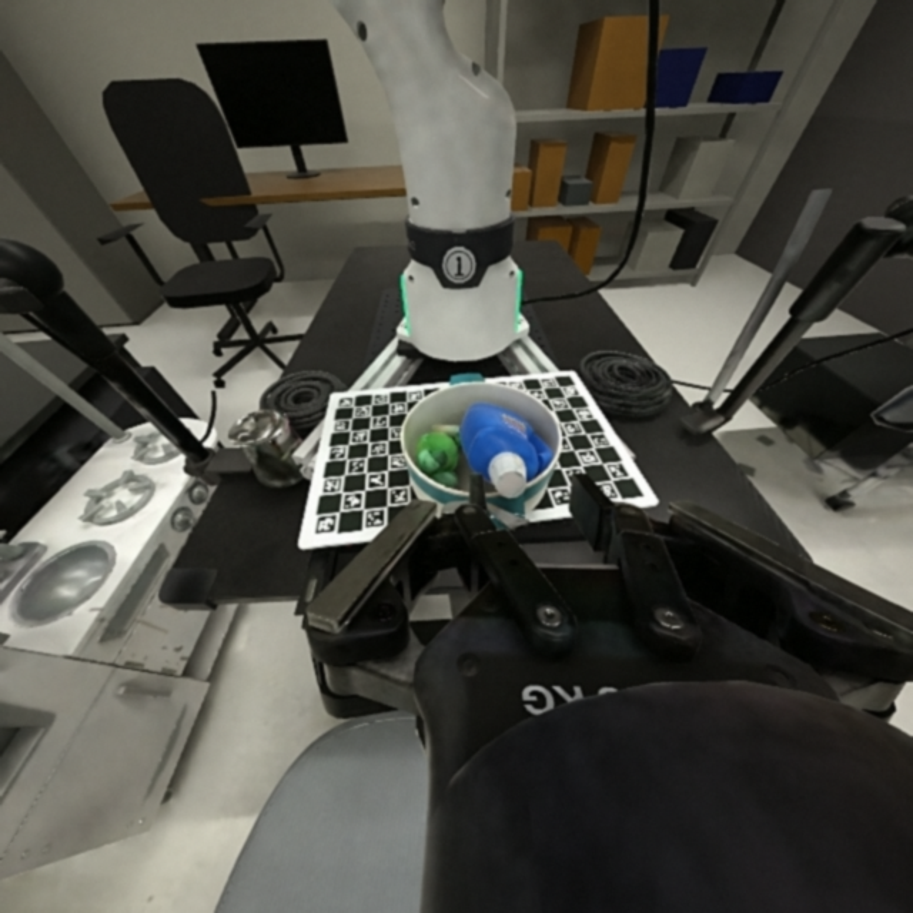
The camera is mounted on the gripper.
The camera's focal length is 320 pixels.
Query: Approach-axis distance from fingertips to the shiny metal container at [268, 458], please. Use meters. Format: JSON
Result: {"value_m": 0.147}
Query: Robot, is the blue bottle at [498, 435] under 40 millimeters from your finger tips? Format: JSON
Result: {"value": false}
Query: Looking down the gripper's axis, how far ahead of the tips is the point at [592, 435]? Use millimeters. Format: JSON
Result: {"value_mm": 163}
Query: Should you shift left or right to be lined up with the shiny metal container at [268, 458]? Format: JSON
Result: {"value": "left"}
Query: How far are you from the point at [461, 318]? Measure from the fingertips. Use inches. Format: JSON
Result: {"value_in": 11.0}
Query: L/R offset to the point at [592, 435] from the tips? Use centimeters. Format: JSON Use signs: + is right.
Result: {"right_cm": 9.8}
